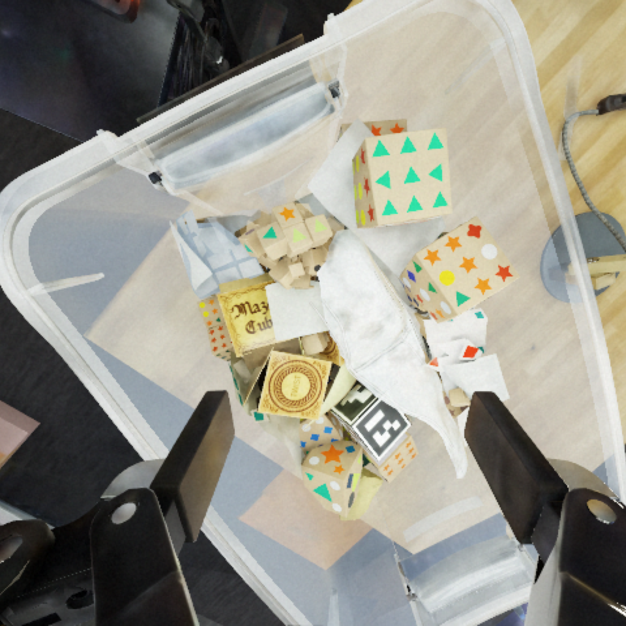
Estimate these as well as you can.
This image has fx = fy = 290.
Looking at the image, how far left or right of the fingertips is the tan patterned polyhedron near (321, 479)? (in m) 0.019 m to the left
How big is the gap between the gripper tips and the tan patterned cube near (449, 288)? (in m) 0.136 m
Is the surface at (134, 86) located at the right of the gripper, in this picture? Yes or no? no
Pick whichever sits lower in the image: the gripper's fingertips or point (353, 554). point (353, 554)
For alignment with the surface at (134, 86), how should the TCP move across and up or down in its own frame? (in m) 0.235 m to the left, 0.180 m up
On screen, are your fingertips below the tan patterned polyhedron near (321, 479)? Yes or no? no
